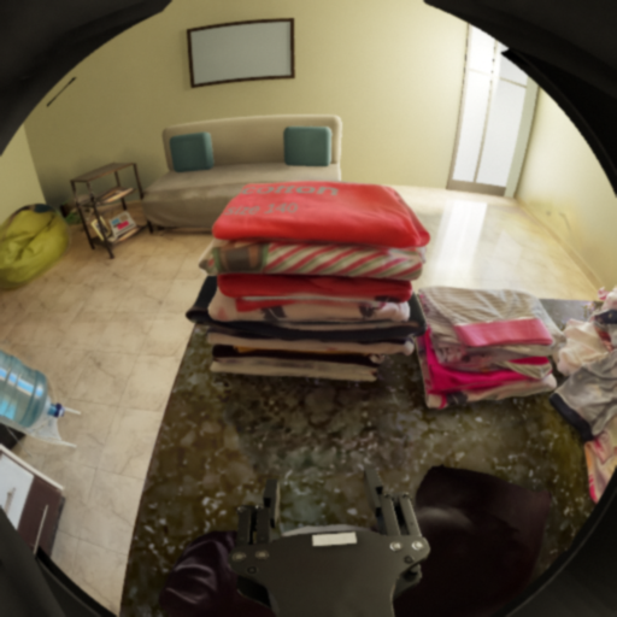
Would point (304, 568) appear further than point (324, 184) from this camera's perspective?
No

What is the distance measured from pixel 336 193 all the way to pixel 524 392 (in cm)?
38.3

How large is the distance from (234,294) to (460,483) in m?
0.331

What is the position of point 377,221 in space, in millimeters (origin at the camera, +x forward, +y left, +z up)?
(296, -68, 86)

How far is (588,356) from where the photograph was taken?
381 millimetres

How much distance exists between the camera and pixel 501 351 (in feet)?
1.196

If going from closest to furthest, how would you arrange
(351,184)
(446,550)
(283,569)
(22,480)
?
(283,569) → (446,550) → (351,184) → (22,480)

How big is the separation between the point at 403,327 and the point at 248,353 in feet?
0.667

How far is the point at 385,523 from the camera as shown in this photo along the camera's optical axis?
5.07 inches

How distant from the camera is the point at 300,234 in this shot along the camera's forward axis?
0.289m

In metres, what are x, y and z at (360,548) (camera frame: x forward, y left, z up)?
(0.110, -0.023, -0.107)

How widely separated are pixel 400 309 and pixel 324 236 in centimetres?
11.0

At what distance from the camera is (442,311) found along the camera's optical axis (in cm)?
39.7

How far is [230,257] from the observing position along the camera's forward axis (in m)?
0.286

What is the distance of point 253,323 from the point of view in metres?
0.336

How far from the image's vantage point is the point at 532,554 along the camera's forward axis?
0.208 meters

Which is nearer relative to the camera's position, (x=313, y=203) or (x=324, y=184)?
(x=313, y=203)
